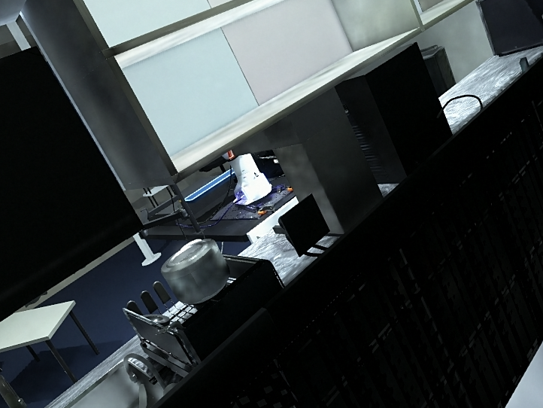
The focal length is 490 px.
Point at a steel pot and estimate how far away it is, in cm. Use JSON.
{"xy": [205, 265], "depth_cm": 128.2}
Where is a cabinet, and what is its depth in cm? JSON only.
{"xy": [362, 3], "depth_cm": 168.6}
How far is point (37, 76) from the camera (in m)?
0.886
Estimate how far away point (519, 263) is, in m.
1.831
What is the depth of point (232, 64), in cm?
150.1
